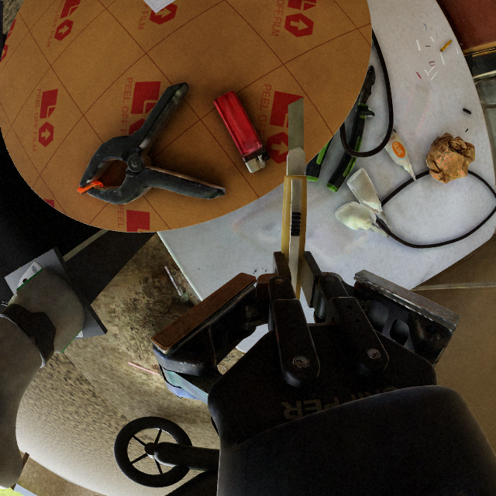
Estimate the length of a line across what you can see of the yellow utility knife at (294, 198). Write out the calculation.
True size ≈ 1.4 cm
Edge pixels: (283, 198), (306, 199)
Size in pixels = √((306 - 283)² + (199 - 198)²) = 23 px
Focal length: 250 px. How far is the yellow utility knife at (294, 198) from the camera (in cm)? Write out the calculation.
Distance from the camera = focal length · true size / size in pixels = 250 · 1.4 / 23 = 15.2 cm
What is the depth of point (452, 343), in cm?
28.3
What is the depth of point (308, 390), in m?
0.066
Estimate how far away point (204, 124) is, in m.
0.210
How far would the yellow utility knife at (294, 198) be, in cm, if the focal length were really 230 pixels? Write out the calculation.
Distance from the camera = focal length · true size / size in pixels = 230 · 1.4 / 23 = 14.0 cm
